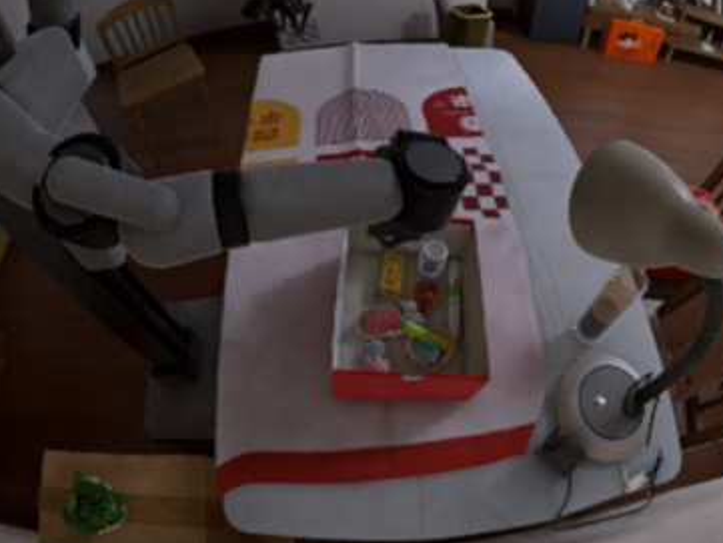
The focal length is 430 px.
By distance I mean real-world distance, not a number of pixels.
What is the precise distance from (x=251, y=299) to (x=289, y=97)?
1.952ft

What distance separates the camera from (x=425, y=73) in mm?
1073

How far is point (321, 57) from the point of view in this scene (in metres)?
1.153

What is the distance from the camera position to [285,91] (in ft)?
3.471

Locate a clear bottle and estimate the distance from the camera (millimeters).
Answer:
[595,327], 584 millimeters

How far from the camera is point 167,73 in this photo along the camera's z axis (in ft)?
5.892

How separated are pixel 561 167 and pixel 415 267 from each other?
17.18 inches

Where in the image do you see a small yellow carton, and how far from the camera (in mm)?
(389, 279), 670 mm

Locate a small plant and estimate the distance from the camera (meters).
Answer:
(89, 511), 0.497 meters

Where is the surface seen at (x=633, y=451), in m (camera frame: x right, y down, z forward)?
(0.411, 0.262, 0.517)

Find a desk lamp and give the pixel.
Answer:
[631,223]

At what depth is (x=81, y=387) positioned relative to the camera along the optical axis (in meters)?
1.423

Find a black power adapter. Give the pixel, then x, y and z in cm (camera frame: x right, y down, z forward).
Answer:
(553, 449), at (26.0, 23.5, 50.4)

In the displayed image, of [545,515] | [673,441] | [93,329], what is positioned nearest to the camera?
[545,515]

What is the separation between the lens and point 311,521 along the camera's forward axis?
514 millimetres

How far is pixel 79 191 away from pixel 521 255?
2.217 feet

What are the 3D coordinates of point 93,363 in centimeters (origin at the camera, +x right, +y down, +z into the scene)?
(-108.5, 34.8, 147.9)

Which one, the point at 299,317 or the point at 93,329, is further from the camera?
the point at 93,329

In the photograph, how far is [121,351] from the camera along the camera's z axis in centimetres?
150.3

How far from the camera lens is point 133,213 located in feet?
0.888

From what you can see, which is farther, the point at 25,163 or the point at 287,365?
the point at 287,365

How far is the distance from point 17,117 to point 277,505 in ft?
1.832
